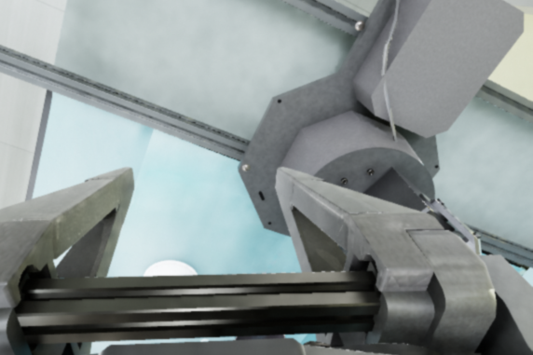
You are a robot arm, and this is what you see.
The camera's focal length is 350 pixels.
> What planar nudge makes the fingers point straight at the surface at (x=460, y=21)?
A) right by 19.4 centimetres, up by 4.8 centimetres
B) right by 19.4 centimetres, down by 4.8 centimetres
C) left by 19.4 centimetres, up by 4.8 centimetres
D) left by 19.4 centimetres, down by 4.8 centimetres
A
> How far does the hand have to reach forward to get level with the surface at (x=299, y=30)?
A) 23.3 centimetres
B) 55.7 centimetres
C) 36.0 centimetres
A
> image from the wrist: is it up or down to get on the surface at (x=299, y=30)
A) up
B) down
A
> Exercise: find the lateral displacement from the fingertips to the surface at (x=124, y=270).
A) right by 13.0 centimetres
B) left by 13.0 centimetres
B
> I need to line up with the surface at (x=299, y=30). How far sideways?
A) left by 9.6 centimetres
B) right by 9.6 centimetres
B
> How far must I push the gripper forward so the fingertips line up with the surface at (x=460, y=21)?
A) 26.1 centimetres
B) 52.9 centimetres
C) 12.9 centimetres
C
